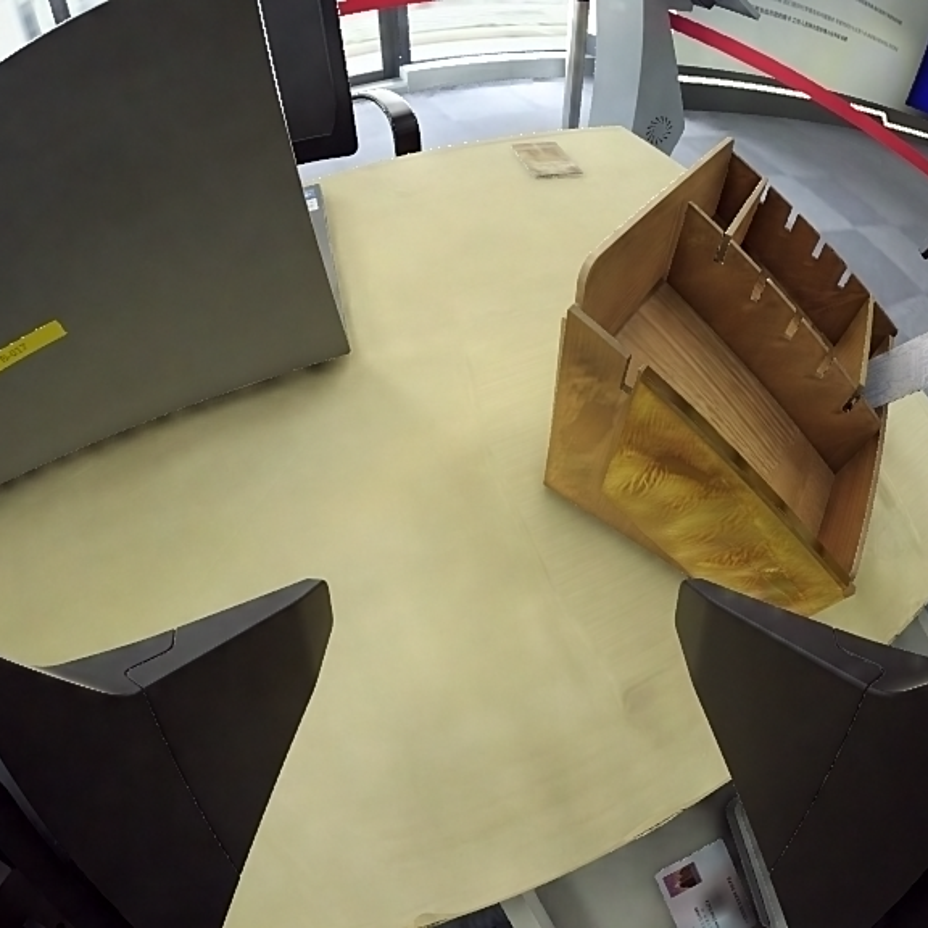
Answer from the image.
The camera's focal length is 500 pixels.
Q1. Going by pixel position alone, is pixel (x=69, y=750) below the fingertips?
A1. Yes.

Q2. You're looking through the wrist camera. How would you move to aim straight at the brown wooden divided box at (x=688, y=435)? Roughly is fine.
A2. In the wrist camera view, aligning the jaws with the brown wooden divided box at (x=688, y=435) takes a move of 6 cm right and 2 cm up.

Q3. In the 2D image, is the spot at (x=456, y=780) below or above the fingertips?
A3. The spot at (x=456, y=780) appears below the fingertips in the 2D image.

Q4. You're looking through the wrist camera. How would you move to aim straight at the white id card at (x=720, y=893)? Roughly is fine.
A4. In the wrist camera view, aligning the jaws with the white id card at (x=720, y=893) takes a move of 15 cm right and 29 cm down.

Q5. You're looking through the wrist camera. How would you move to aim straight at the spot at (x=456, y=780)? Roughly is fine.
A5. In the wrist camera view, aligning the jaws with the spot at (x=456, y=780) takes a move of 2 cm left and 13 cm down.

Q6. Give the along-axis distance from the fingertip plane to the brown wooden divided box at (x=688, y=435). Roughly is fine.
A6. Only counting the approach direction, the brown wooden divided box at (x=688, y=435) is forward of the fingertip plane by 8 cm.

